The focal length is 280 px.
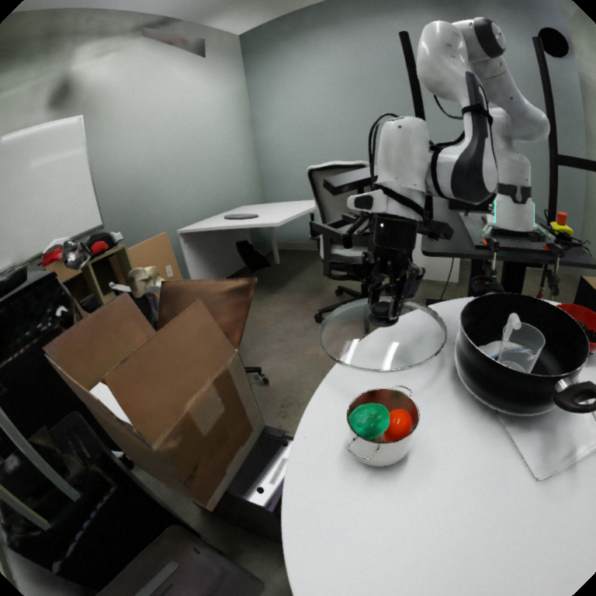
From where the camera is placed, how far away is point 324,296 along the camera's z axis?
2.310m

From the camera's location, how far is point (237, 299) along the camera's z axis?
1.798 feet

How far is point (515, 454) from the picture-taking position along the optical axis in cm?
26.2

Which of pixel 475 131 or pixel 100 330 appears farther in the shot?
pixel 100 330

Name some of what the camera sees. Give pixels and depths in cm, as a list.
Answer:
- black pot (556,362): 35.6 cm
- carton (157,418): 35.9 cm
- clear measuring cup (514,348): 33.7 cm
- glass lid (379,344): 43.8 cm

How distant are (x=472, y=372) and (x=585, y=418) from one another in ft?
0.800

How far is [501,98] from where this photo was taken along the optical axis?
466mm

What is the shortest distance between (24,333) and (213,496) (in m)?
0.903

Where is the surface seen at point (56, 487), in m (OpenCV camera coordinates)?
(-0.562, 0.441, 0.363)

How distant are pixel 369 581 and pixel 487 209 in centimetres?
137.0

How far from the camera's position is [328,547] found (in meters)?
0.225

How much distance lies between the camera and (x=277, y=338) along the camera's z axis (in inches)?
73.13

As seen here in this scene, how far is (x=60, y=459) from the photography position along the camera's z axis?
0.389 metres

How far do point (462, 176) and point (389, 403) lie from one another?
359 millimetres

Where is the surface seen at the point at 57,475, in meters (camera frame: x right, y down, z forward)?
(-0.508, 0.375, 0.346)

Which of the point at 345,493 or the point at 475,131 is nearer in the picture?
the point at 345,493

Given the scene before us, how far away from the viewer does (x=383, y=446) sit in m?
0.287

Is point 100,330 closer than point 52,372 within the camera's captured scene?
Yes
